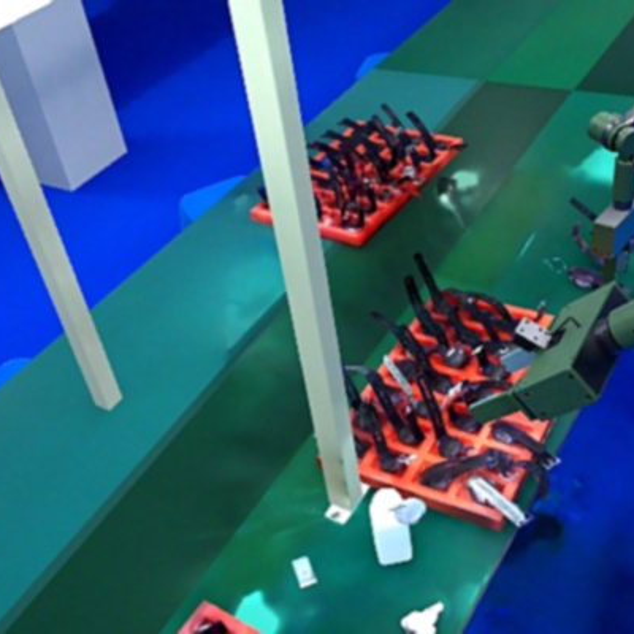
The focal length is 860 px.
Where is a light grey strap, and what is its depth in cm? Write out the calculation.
Pixel: (485, 487)
Opposite edges: (466, 480), (532, 519)
Apparent span = √((532 - 466)² + (519 - 480)²) = 77 px
Real span ≈ 12.5 cm
Distance = focal length · real span / apparent span = 860 · 12.5 / 77 = 139.6 cm
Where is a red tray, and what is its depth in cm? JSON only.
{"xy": [357, 170], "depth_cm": 218.5}
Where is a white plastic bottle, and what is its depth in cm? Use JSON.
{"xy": [393, 514], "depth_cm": 127.0}
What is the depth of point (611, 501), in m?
2.266
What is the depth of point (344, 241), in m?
2.027
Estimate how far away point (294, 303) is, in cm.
117.1
